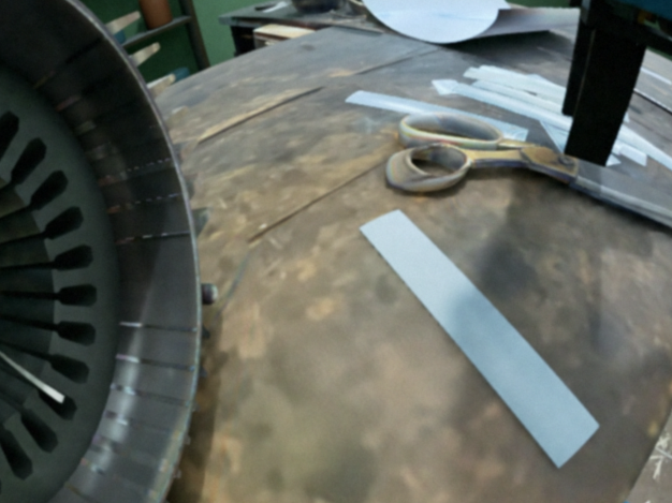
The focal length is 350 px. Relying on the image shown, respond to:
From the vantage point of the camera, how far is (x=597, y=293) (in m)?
0.127

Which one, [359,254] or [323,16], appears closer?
[359,254]

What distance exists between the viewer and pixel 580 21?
130mm

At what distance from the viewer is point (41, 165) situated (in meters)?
0.080

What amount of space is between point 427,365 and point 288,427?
0.181ft

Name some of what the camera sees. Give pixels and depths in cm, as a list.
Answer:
- scissors (633, 202): 15.2 cm
- curled white sheet (436, 8): 46.3 cm
- white strip (463, 299): 13.5 cm

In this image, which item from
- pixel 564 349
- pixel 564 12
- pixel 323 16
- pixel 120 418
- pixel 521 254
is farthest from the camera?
pixel 323 16

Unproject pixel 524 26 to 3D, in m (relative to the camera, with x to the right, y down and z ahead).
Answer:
(0.211, -0.263, 0.308)

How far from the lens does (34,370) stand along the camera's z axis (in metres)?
0.077

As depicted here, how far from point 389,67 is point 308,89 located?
0.090 meters

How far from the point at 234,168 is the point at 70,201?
0.460 feet

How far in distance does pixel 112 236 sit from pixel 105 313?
0.028 m

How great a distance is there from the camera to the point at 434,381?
0.117 m

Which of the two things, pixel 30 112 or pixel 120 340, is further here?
pixel 120 340

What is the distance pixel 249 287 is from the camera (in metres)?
0.157

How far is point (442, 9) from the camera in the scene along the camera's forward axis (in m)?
0.463

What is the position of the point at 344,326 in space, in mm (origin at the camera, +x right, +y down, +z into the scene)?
(3, 30, 137)

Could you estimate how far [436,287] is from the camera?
5.54 inches
